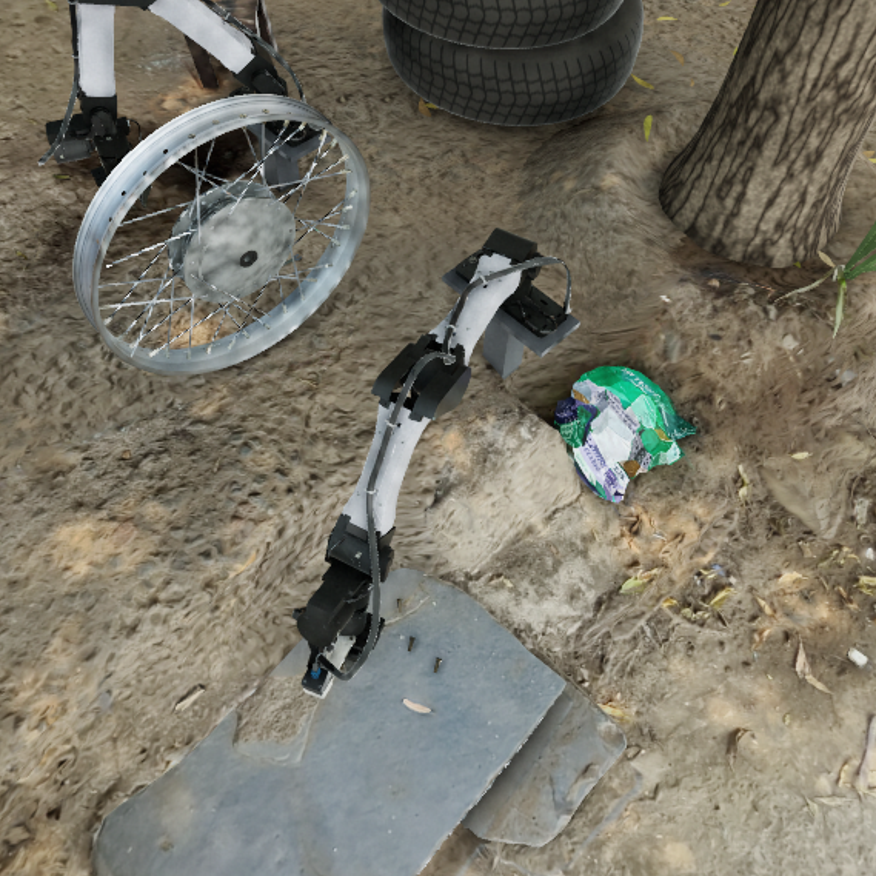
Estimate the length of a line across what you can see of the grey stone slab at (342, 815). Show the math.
True size: about 35.0 cm
Edge pixels: (224, 718), (416, 875)
Size in pixels = sqrt((416 - 224)^2 + (875 - 718)^2) = 248 px
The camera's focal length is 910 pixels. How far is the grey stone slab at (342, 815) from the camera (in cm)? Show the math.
Depth = focal length * true size / size in pixels = 910 * 35.0 / 248 = 128.4 cm
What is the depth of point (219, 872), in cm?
123.1
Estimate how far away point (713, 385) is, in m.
1.668
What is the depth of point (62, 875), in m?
1.230
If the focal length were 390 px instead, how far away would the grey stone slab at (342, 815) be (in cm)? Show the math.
Depth = focal length * true size / size in pixels = 390 * 35.0 / 248 = 55.0 cm
